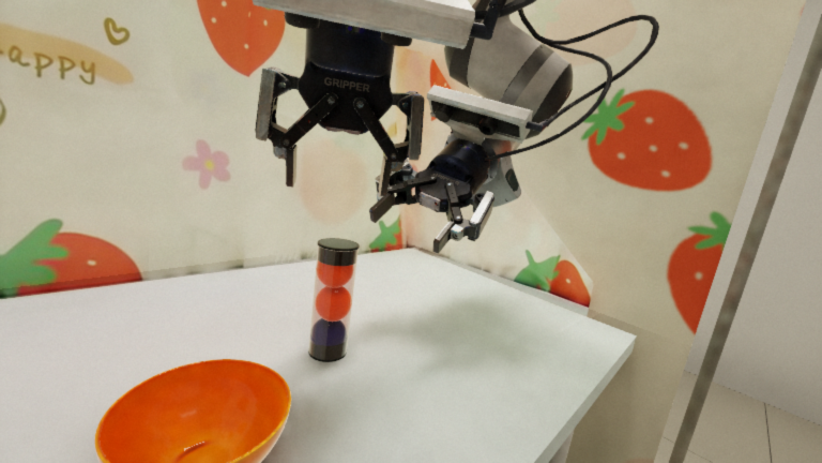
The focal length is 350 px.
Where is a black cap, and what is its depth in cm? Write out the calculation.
Position in the image: (329, 245)
Edge pixels: (318, 244), (359, 244)
Apparent size = 359 - 318 = 41 px
True size ~ 4.6 cm
Depth = focal length * true size / apparent size = 350 * 4.6 / 41 = 39.3 cm
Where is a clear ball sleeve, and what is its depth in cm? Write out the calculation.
Position in the image: (325, 317)
Edge pixels: (327, 362), (337, 250)
Apparent size = sqrt((337 - 327)**2 + (362 - 250)**2) = 112 px
True size ~ 13.2 cm
Depth = focal length * true size / apparent size = 350 * 13.2 / 112 = 41.2 cm
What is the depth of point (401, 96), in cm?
32.7
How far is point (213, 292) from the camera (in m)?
0.542
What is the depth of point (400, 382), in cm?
39.0
